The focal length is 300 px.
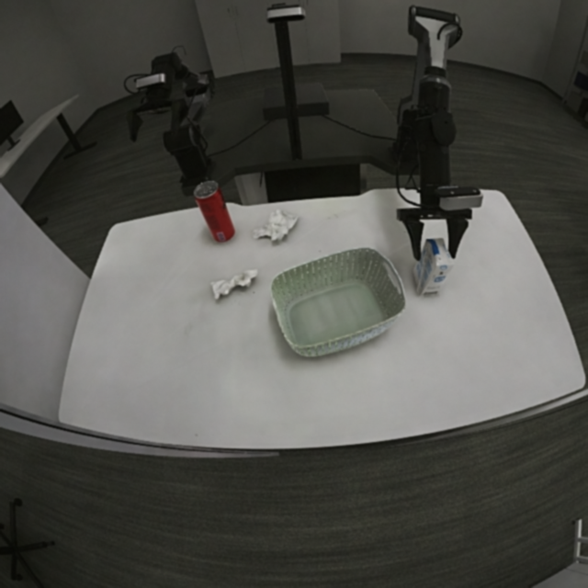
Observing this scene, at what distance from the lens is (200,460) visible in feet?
3.583

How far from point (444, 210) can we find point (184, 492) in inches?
53.52

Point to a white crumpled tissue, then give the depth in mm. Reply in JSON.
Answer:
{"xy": [270, 229], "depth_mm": 657}

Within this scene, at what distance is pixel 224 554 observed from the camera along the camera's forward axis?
2.847 ft

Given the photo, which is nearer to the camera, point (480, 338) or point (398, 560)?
point (480, 338)

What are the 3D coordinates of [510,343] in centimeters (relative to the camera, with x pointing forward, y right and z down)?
(48.3, 43.7, 9.9)

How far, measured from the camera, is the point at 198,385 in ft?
1.682

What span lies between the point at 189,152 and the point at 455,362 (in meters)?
0.789

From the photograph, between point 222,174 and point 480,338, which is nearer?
point 480,338

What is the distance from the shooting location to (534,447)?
0.920 m

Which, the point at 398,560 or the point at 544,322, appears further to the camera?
the point at 398,560

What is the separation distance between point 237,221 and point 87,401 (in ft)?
1.816

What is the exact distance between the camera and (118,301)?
63.0 centimetres

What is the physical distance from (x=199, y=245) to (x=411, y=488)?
1.169 m

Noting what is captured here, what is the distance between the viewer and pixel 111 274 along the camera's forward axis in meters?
0.678

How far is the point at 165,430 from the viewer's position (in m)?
0.472

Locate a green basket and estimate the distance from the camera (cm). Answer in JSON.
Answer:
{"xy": [308, 318], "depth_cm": 55.7}

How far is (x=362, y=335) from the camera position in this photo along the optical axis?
18.14 inches

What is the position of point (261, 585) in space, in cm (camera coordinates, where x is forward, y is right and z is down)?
(78.5, -13.3, 118.5)

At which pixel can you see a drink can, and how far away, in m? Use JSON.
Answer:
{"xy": [211, 201], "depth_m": 0.568}
